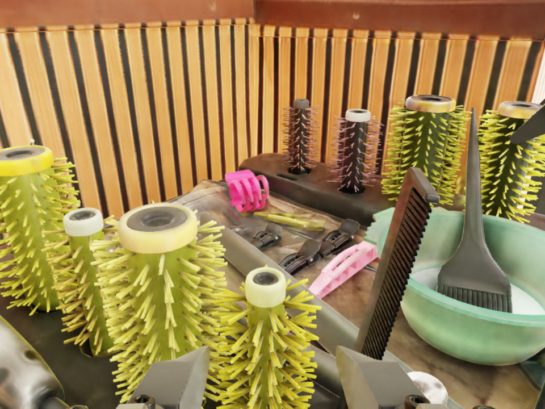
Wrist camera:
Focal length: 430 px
From the camera, the pink round brush at (299, 114) is more distant than the surface at (269, 279) by 0.31 meters.
Seen from the camera, the standing comb at (395, 247) lies at a depth of 0.15 meters.
The estimated distance from the yellow hair clip at (286, 220) to the surface at (343, 380) is 0.29 meters.
Relative to the camera, the small green round brush at (270, 288) sits at a depth of 0.14 meters.
The surface at (245, 337) appears at a camera distance of 0.14 meters.
The pink hair clip at (321, 286) appears at a camera distance of 0.31 meters.
The distance of the standing comb at (395, 247) from the pink hair clip at (321, 286) is about 0.17 meters.
The yellow hair clip at (286, 220) sits 0.42 meters from the camera.
